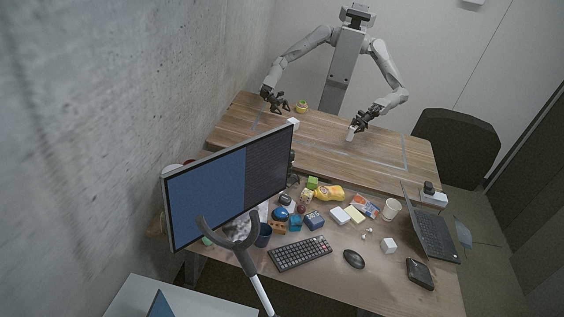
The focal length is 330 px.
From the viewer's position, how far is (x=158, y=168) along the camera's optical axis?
1.473 m

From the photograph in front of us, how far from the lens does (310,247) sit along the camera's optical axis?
1.557 m

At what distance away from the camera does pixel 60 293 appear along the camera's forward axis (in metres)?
1.016

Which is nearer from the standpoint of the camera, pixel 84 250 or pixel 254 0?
pixel 84 250

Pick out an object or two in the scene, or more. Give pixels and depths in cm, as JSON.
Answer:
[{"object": "yellow mustard bottle", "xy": [339, 195], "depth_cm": 183.4}, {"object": "black wallet", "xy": [421, 278], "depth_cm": 152.3}, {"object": "white rounded block", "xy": [339, 216], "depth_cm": 174.2}, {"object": "white paper cup", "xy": [392, 207], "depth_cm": 182.8}, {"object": "monitor", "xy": [228, 171], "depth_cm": 131.8}, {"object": "black laptop", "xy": [435, 236], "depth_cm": 177.1}]

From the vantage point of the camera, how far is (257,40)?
268.8cm

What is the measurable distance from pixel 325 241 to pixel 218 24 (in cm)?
121.8

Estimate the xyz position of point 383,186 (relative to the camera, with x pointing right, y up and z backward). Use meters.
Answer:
(0.601, -0.166, -1.979)

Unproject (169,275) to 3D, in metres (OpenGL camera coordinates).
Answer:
(-0.701, -0.732, -2.082)

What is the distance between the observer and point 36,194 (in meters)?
0.811

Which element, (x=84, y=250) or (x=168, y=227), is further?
(x=168, y=227)

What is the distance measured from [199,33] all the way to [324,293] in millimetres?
1269

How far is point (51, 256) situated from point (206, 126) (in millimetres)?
1177

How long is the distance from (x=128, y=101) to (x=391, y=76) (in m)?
2.006

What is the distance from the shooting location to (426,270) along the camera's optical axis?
1560 millimetres

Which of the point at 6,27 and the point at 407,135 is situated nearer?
the point at 6,27

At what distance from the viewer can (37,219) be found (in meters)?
0.835

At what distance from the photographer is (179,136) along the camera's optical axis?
1.608 meters
